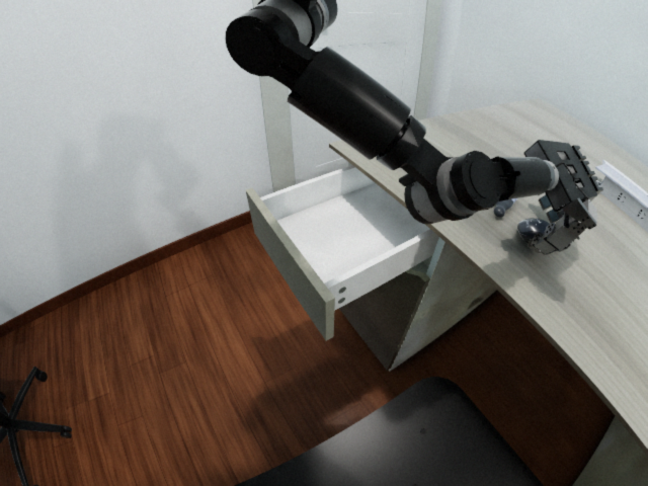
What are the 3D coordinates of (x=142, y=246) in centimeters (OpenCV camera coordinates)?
(-87.0, 1.7, 133.8)

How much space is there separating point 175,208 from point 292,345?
802 mm

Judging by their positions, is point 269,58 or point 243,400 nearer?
point 269,58

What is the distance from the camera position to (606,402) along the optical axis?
0.281 m

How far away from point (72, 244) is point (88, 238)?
8.9cm

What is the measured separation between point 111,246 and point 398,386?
1361 millimetres

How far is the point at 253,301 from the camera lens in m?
1.283

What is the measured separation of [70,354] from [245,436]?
35.87 inches

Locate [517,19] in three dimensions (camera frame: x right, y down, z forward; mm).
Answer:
(1013, -1166, 1132)

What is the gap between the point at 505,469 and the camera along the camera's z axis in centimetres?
47.5

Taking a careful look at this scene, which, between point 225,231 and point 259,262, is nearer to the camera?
point 259,262

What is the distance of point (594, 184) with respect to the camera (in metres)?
0.371

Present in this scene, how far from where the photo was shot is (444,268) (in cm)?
66.9

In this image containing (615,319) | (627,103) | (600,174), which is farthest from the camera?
(627,103)

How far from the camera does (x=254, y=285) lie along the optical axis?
4.402 feet

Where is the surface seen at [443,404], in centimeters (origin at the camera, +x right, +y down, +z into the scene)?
(26.6, 35.8, 60.1)

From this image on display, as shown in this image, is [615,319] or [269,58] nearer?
[269,58]

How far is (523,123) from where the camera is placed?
897 mm

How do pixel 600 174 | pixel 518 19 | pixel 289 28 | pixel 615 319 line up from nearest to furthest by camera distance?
pixel 289 28 < pixel 615 319 < pixel 600 174 < pixel 518 19

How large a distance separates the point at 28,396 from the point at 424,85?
264.2 cm

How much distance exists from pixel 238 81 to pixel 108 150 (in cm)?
58.3

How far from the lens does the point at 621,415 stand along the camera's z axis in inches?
10.12

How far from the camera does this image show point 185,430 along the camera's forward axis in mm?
890
